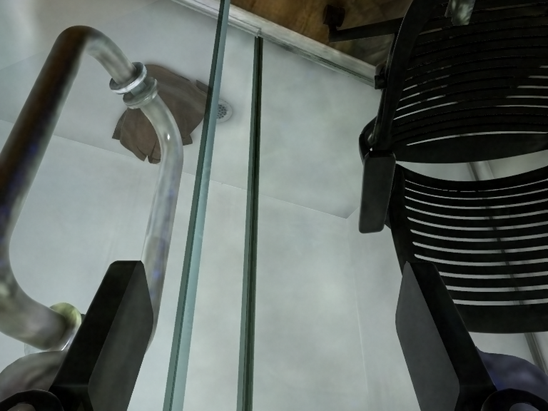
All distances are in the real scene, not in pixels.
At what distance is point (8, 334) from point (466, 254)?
87.6 cm

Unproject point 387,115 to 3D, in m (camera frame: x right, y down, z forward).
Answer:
(0.238, -0.188, 0.945)

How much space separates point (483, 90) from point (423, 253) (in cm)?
37.7

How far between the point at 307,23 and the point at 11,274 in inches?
50.23

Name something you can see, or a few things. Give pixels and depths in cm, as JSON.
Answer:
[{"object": "black chair", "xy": [496, 45], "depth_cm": 86.6}]

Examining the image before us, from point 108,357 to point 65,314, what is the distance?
0.159m

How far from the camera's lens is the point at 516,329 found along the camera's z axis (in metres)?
0.869

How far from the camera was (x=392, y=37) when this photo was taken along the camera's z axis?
1359 millimetres

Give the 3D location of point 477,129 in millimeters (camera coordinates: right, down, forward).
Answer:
(472, -176, 1041)

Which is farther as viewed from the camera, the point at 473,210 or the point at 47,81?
the point at 473,210

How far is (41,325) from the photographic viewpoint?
207 mm

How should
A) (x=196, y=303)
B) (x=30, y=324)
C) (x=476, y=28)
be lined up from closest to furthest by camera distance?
(x=30, y=324), (x=476, y=28), (x=196, y=303)

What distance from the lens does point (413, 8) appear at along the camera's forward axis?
2.507ft

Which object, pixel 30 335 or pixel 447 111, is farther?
pixel 447 111

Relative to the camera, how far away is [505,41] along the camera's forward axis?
0.858 meters

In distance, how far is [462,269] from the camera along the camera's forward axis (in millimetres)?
897

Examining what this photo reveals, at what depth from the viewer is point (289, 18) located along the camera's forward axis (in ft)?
4.302

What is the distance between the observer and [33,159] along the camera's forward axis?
22.6 centimetres
